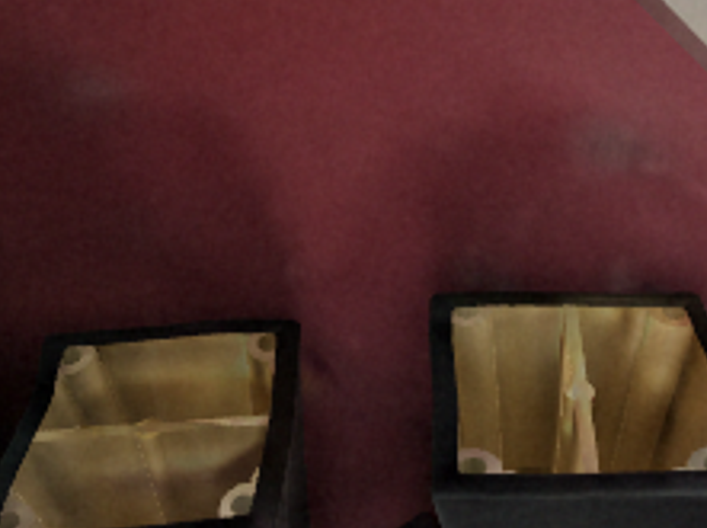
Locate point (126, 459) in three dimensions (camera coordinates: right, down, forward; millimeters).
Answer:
(-45, 39, 215)

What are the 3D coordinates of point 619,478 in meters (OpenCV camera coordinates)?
(0.047, 0.038, 0.176)

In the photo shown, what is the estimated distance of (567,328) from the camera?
0.684 ft

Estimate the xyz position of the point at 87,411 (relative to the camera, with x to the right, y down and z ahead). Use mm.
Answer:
(-56, 32, 230)

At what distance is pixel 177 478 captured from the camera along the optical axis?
0.218 metres

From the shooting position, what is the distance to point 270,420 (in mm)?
205

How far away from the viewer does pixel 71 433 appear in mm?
212

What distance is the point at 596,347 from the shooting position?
22.0 centimetres

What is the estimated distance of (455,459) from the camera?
182 millimetres

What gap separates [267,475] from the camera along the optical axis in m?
0.195

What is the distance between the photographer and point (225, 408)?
0.239 meters

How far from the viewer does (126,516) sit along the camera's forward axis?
0.739 ft
